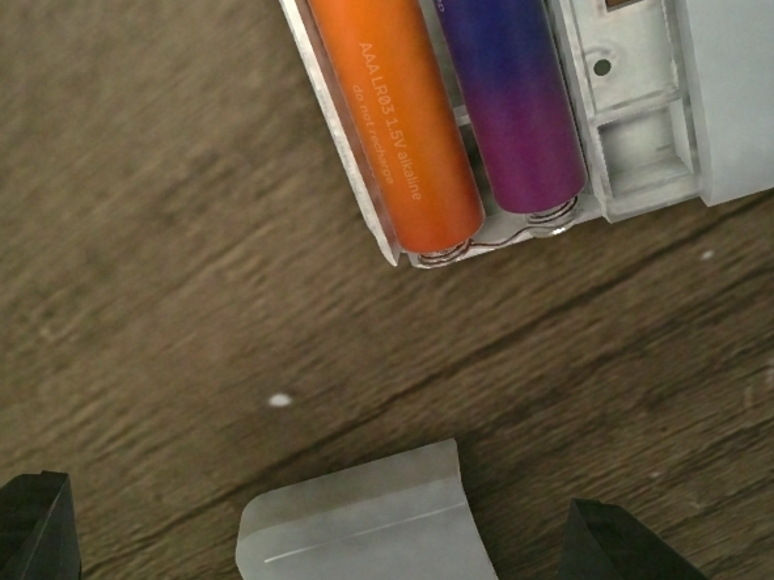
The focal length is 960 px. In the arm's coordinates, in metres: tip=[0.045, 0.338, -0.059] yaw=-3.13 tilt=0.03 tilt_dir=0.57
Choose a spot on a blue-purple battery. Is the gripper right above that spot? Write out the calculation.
Blue-purple battery: pixel (495, 96)
Spot straight below the gripper: (335, 349)
Offset right in the picture ≈ 0.014 m
Offset up in the picture ≈ 0.042 m
Picture right, in the arm's axes = (cos(yaw), sin(yaw)) = (cos(-3.13), sin(-3.13)) = (-1.000, -0.012)
Picture up, in the arm's axes = (-sin(yaw), cos(yaw)) = (0.012, -1.000)
Move = offset right × picture right + offset up × picture up = 0.014 × (-1.000, -0.012) + 0.042 × (0.012, -1.000) = (-0.013, -0.042) m
Goal = tip + move = (0.045, 0.338) + (-0.013, -0.042) = (0.032, 0.296) m
Length of the move = √((-0.013)² + (-0.042)²) = 0.044 m
Lined up (within 0.02 m)? 0.044 ≥ 0.02, so no
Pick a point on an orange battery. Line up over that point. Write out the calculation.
Orange battery: pixel (428, 152)
Spot straight below the gripper: (335, 349)
Offset right in the picture ≈ 0.008 m
Offset up in the picture ≈ 0.036 m
Picture right, in the arm's axes = (cos(yaw), sin(yaw)) = (cos(-3.13), sin(-3.13)) = (-1.000, -0.012)
Picture up, in the arm's axes = (-sin(yaw), cos(yaw)) = (0.012, -1.000)
Move = offset right × picture right + offset up × picture up = 0.008 × (-1.000, -0.012) + 0.036 × (0.012, -1.000) = (-0.008, -0.036) m
Goal = tip + move = (0.045, 0.338) + (-0.008, -0.036) = (0.037, 0.302) m
Length of the move = √((-0.008)² + (-0.036)²) = 0.037 m
Lined up to begin with (within 0.02 m)? 0.037 ≥ 0.02, so no
